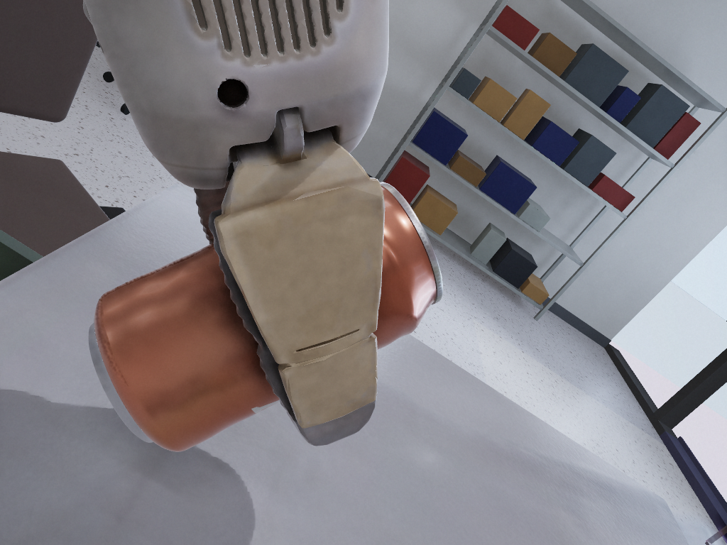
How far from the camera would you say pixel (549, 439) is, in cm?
about 56.2 centimetres

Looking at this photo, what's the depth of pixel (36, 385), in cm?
about 26.8 centimetres

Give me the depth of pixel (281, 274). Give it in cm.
about 15.1 centimetres

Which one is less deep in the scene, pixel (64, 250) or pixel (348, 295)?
pixel (348, 295)

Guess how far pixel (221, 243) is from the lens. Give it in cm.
about 14.2 centimetres

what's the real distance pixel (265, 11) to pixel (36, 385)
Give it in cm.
about 23.1 centimetres

